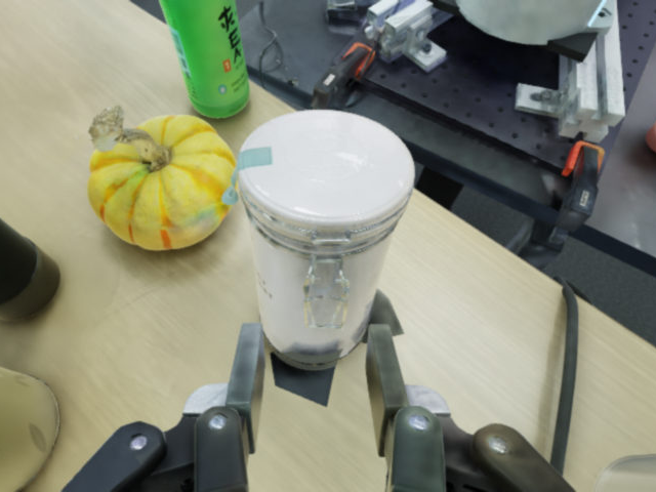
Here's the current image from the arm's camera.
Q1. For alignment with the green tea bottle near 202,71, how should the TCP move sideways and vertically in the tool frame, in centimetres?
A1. left 10.3; up 5.7

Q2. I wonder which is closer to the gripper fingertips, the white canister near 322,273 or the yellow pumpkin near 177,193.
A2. white canister

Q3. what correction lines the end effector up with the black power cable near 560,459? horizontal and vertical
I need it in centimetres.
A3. right 17.2; down 16.6

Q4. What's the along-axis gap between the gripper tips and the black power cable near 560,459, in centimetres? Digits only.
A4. 6.9

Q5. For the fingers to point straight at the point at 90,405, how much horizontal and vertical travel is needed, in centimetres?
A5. left 17.2; down 16.2

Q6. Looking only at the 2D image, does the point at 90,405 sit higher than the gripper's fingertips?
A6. no

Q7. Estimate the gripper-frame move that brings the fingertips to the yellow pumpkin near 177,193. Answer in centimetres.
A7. left 10.7; down 2.1; forward 20.0

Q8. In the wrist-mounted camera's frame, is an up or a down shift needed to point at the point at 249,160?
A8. up

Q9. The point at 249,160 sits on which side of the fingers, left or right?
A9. left

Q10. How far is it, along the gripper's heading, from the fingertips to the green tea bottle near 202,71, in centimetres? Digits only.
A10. 31.6

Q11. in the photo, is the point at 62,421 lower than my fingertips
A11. yes

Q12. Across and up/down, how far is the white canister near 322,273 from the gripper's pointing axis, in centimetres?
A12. right 0.5; down 1.8

